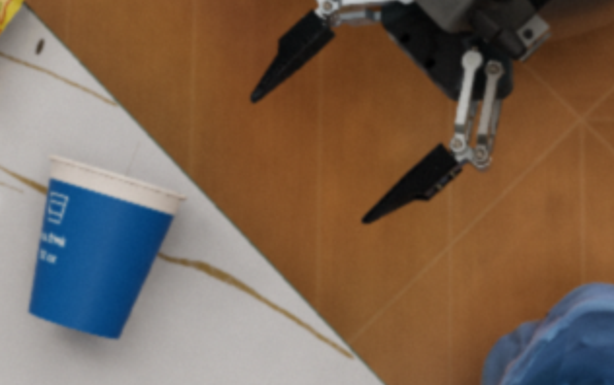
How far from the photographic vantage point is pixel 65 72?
113.7cm

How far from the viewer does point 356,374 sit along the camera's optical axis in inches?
43.06

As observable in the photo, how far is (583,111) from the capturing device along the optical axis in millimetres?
1899

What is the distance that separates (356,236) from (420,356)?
0.145 m

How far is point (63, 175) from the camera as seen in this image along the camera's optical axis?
105.0 centimetres

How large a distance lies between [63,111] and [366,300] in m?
0.783

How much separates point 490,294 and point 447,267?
53 millimetres

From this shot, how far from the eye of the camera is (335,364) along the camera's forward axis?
1095mm

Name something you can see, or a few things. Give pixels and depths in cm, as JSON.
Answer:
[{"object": "blue paper cup", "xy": [86, 267], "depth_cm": 104.2}]

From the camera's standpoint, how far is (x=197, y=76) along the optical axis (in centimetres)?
191.8

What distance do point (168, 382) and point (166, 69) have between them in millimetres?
866

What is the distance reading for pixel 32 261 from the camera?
3.652 feet

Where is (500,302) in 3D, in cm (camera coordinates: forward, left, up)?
(186.1, -20.3, -11.6)

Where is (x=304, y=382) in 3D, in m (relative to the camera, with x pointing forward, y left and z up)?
(1.094, 0.002, -0.118)

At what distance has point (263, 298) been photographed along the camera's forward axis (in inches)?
43.49
